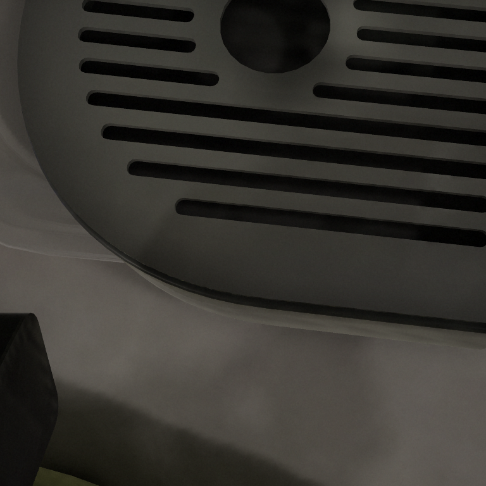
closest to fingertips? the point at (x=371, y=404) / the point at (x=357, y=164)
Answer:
The point at (x=357, y=164)
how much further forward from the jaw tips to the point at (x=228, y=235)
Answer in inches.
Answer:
0.4 inches
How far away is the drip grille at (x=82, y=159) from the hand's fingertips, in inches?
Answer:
2.0 inches
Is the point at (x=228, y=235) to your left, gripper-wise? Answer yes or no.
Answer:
Yes
